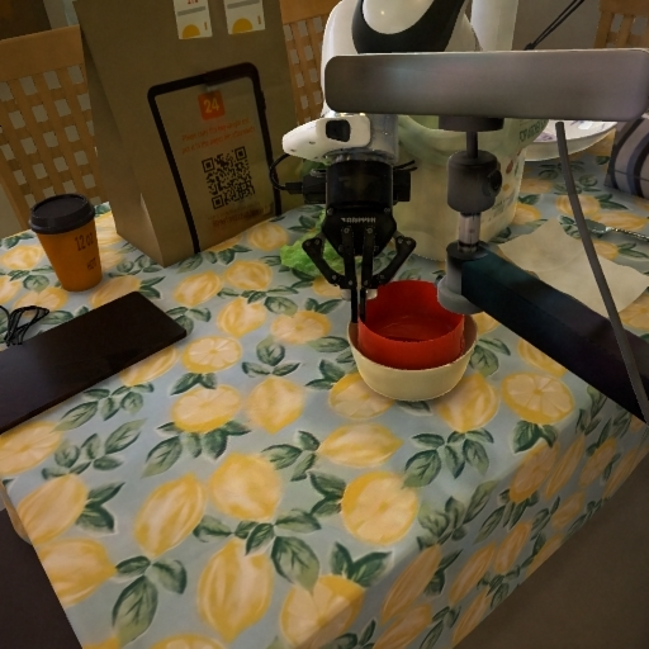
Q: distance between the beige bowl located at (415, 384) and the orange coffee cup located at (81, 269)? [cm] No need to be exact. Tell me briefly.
Roughly 54 centimetres in a straight line.
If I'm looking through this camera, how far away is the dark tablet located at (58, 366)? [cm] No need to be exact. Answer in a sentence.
It's 78 centimetres away.
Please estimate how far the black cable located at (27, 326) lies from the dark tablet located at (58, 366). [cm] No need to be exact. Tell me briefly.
approx 12 centimetres
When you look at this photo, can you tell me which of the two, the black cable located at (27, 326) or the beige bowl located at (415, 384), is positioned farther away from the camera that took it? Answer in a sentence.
The black cable is more distant.
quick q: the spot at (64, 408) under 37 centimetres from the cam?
no
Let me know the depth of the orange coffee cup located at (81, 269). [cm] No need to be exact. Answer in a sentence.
I'd estimate 90 centimetres.
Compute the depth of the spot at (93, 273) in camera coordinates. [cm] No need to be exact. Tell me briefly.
About 92 centimetres.
